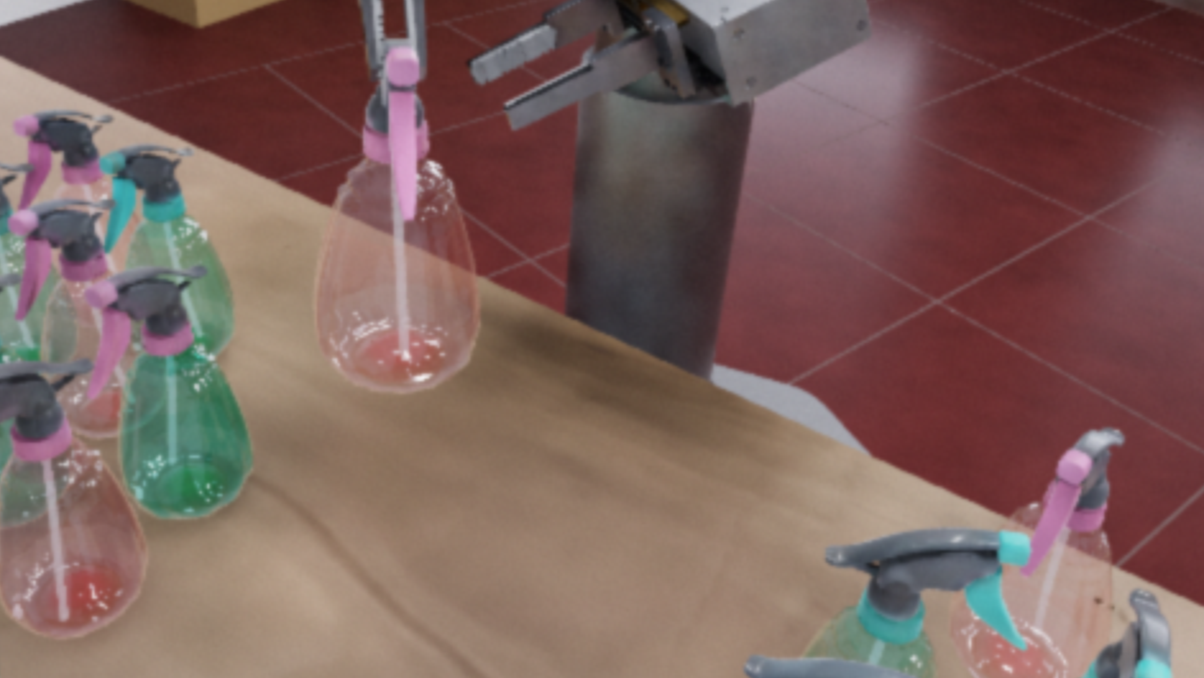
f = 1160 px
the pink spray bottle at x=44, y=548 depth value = 66.3 cm
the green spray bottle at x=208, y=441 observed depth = 75.9 cm
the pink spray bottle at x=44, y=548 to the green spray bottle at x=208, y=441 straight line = 12.5 cm
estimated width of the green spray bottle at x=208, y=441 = 8.2 cm
